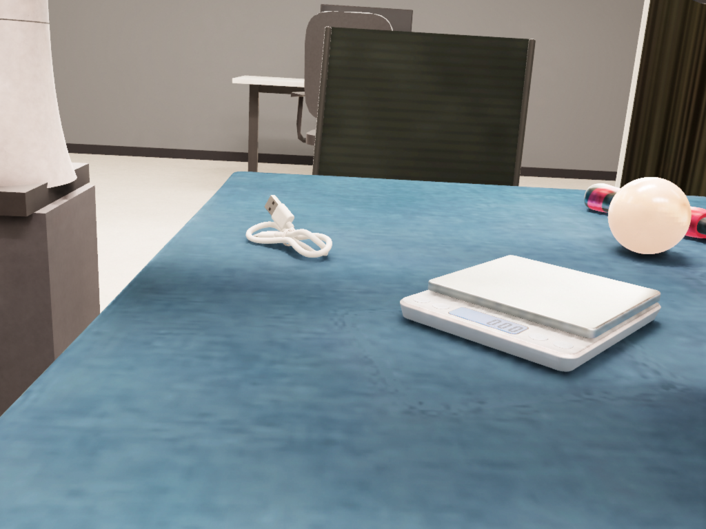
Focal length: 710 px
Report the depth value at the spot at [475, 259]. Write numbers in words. fifty-three centimetres
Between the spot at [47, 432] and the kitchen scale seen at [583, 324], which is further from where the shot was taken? the kitchen scale seen at [583, 324]
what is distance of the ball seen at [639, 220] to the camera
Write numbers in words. fifty-five centimetres
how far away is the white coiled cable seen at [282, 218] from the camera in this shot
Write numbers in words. fifty-three centimetres
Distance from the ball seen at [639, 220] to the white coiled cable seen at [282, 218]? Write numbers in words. twenty-seven centimetres
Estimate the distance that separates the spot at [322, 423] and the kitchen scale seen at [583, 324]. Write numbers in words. fifteen centimetres
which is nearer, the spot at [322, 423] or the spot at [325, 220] the spot at [322, 423]
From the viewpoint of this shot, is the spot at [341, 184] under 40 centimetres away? no
